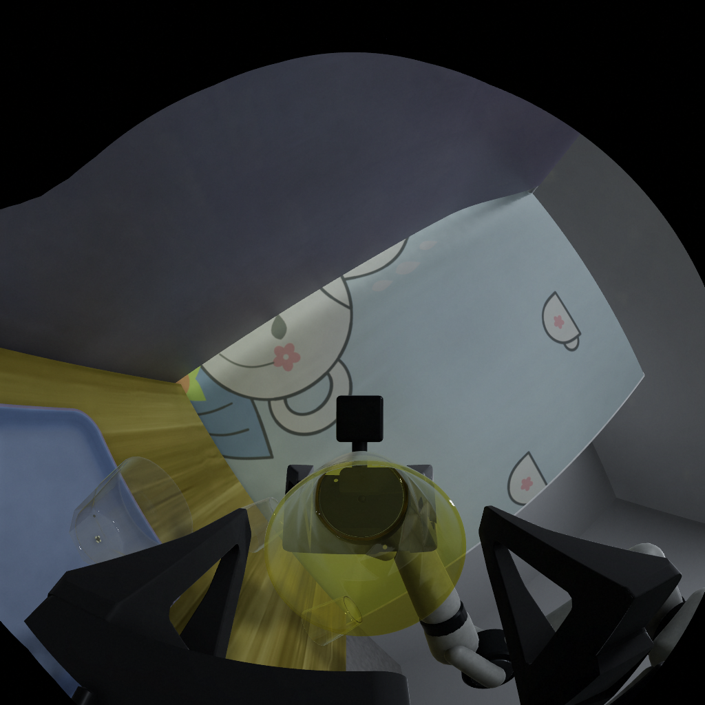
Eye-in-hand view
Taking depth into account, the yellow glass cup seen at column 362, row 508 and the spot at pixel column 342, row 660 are 47 centimetres apart.
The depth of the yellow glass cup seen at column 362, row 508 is 19 centimetres.
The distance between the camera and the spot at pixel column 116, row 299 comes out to 29 centimetres.
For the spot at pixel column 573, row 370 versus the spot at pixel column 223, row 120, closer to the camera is the spot at pixel column 223, row 120.
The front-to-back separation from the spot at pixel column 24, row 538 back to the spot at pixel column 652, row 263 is 102 centimetres.
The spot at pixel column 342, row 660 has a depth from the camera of 40 centimetres.
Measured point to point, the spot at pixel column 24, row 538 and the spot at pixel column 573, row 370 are 93 centimetres apart.
